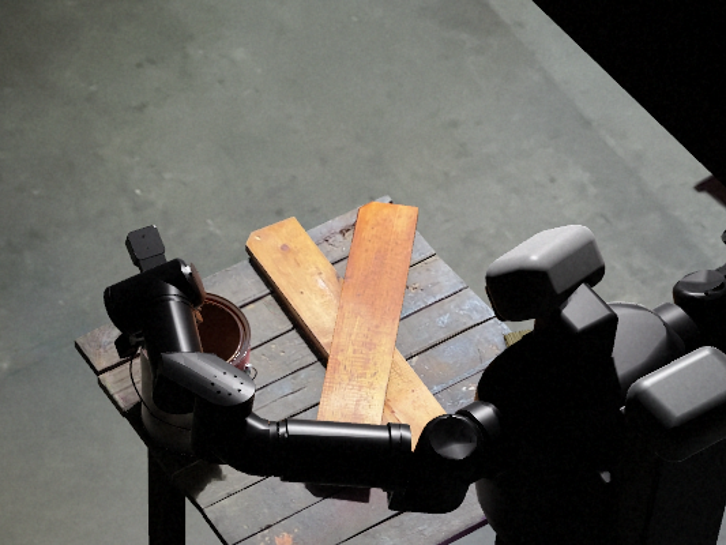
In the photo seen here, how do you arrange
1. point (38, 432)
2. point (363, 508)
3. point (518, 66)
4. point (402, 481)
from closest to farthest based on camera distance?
point (402, 481) → point (363, 508) → point (38, 432) → point (518, 66)

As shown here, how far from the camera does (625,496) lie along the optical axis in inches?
145.68

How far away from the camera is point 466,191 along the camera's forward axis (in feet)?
19.263

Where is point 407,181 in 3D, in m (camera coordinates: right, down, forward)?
(0.094, -0.189, 5.881)

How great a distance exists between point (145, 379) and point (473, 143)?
1831mm

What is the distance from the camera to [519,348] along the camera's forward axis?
381.1 centimetres

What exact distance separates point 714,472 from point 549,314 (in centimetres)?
30.1

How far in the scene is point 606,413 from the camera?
3758 millimetres

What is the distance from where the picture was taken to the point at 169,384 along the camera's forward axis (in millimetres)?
3763

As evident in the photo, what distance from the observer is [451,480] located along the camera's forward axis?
12.180ft

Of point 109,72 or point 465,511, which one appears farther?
point 109,72

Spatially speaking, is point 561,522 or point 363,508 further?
point 363,508

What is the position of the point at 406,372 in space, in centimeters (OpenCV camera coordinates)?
(6.9, 15.8, 444.4)

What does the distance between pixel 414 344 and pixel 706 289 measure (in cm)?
74.3

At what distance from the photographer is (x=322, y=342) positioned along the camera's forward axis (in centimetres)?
447.6

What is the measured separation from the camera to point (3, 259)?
568.0 centimetres

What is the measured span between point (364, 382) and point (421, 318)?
0.655 feet
